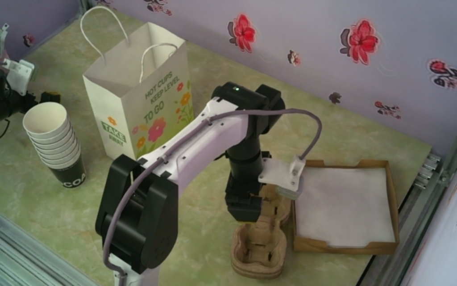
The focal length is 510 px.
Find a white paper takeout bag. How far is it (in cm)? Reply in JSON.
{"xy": [155, 76], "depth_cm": 105.6}
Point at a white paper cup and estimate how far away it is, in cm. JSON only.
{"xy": [45, 121], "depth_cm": 109.8}
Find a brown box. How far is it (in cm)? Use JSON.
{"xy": [383, 248], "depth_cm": 102.9}
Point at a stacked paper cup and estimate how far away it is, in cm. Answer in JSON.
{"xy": [72, 155], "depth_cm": 110.1}
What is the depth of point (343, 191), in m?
1.119
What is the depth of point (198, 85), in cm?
138.9
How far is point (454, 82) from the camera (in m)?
1.074
